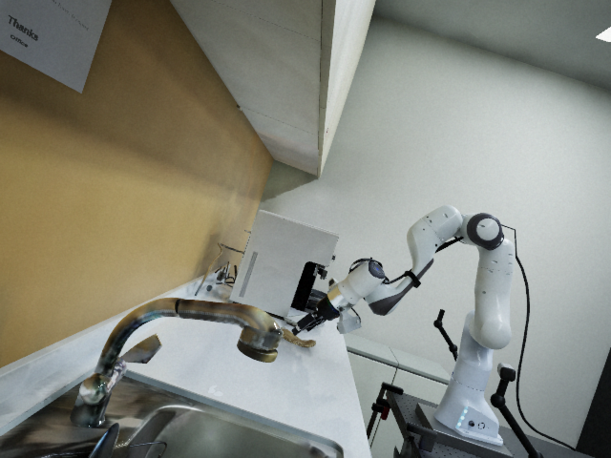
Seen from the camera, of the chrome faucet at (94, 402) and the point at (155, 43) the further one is the point at (155, 43).
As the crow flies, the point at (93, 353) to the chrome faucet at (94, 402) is 28.0 centimetres.
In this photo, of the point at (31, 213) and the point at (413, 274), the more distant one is the point at (413, 274).
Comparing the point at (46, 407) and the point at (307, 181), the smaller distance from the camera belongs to the point at (46, 407).
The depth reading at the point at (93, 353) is 95.9 centimetres.
